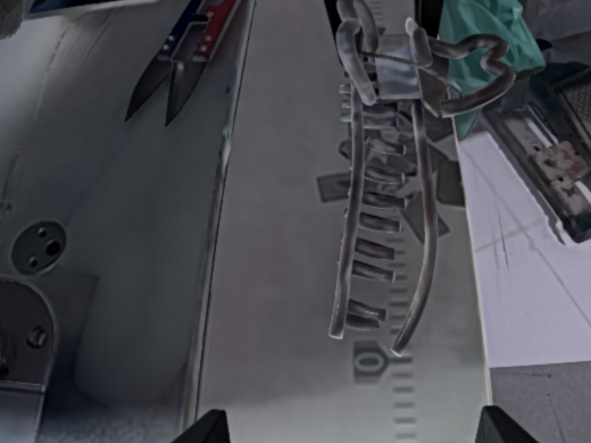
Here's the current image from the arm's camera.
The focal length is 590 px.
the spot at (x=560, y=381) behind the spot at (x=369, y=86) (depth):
0.523 m
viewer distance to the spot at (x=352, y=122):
0.149 m
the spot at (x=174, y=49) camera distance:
0.274 m
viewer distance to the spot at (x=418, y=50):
0.131 m
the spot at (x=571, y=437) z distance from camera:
0.617 m
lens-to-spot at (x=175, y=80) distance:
0.265 m
